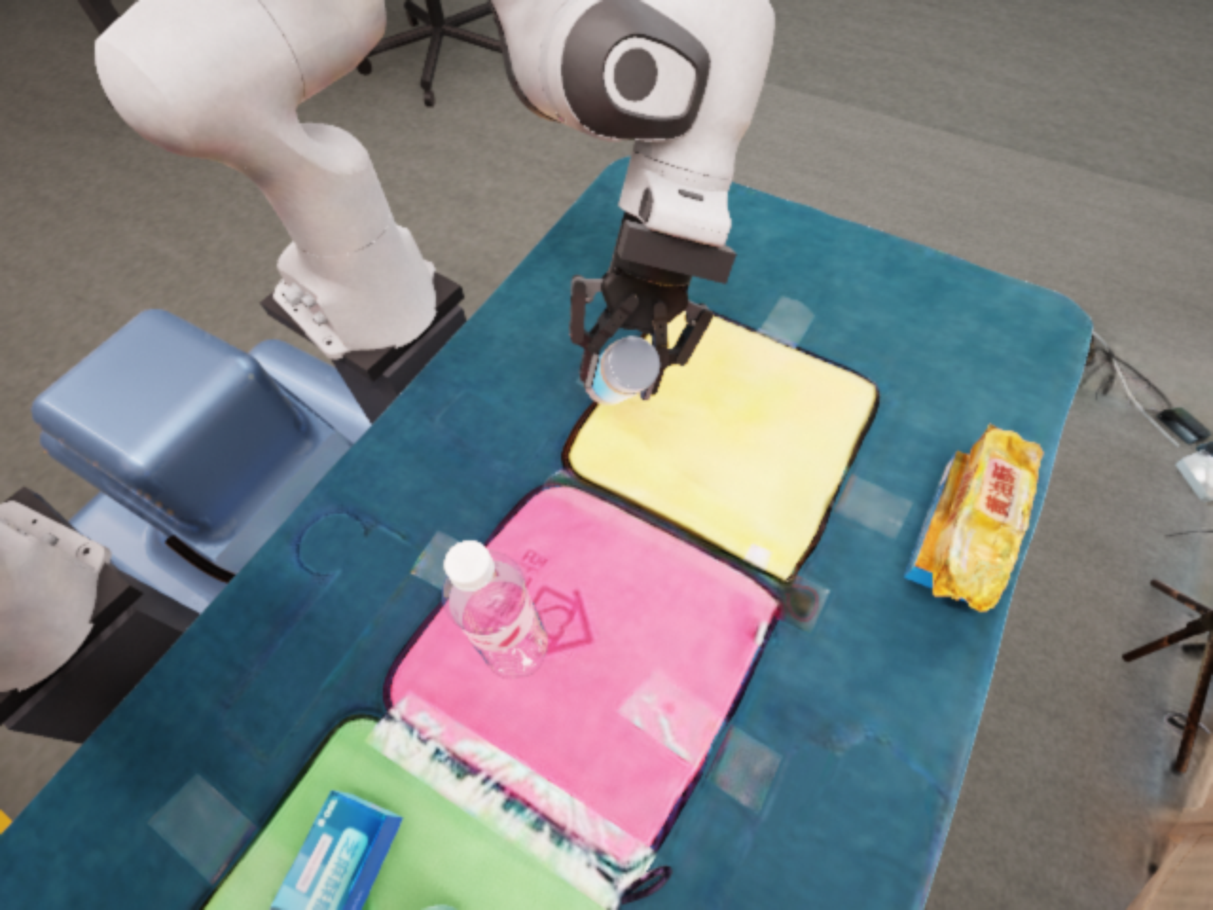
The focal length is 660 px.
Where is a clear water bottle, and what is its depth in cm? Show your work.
Position in the image: (495, 622)
Endpoints: (468, 638), (530, 599)
Apparent size = sqrt((530 - 468)^2 + (638 - 599)^2) = 73 px
True size: about 5.5 cm
Depth = focal length * true size / apparent size = 660 * 5.5 / 73 = 49.7 cm
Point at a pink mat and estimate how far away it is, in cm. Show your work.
Position in the image: (635, 601)
Endpoints: (523, 764), (649, 525)
Apparent size = sqrt((649 - 523)^2 + (764 - 525)^2) = 270 px
True size: about 25.8 cm
Depth = focal length * true size / apparent size = 660 * 25.8 / 270 = 63.1 cm
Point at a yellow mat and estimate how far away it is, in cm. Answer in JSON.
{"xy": [698, 469], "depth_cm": 73.0}
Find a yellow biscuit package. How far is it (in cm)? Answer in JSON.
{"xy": [990, 491], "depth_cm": 62.3}
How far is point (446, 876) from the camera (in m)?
0.542
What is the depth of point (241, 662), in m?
0.642
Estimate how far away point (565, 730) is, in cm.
59.6
